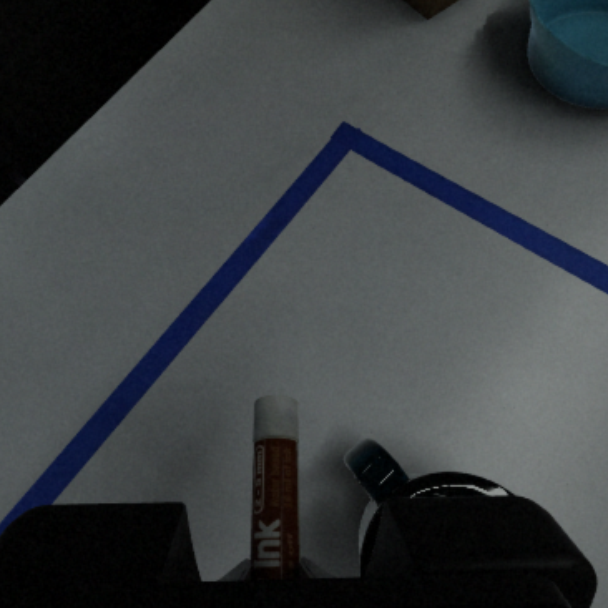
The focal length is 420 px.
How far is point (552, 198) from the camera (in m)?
0.38
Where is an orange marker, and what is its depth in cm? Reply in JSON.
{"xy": [279, 484], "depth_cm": 14.5}
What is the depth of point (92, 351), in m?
0.37
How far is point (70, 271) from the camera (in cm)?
40.2
